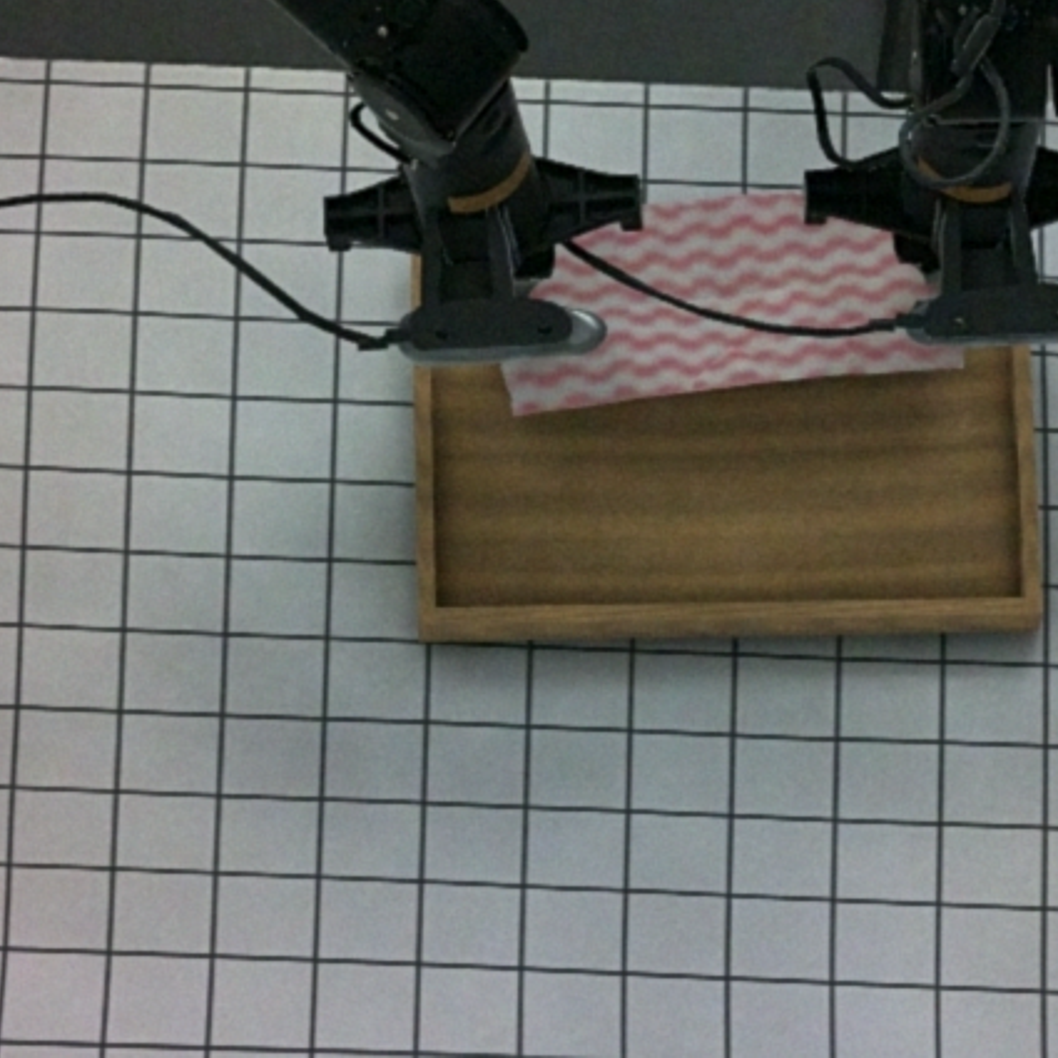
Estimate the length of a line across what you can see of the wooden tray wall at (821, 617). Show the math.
Actual size ≈ 29.0 cm
Edge pixels: (418, 624), (1042, 614)
Size in pixels = √((1042 − 418)² + (624 − 614)²) = 624 px
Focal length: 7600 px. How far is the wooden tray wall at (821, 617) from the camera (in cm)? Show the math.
Distance = focal length × actual size ÷ size in pixels = 7600 × 29.0 ÷ 624 = 353.2 cm
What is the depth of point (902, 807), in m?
3.52
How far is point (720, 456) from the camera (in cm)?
357.0
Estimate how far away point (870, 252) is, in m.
3.56
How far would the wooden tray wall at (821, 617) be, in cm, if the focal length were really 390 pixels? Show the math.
Distance = focal length × actual size ÷ size in pixels = 390 × 29.0 ÷ 624 = 18.1 cm
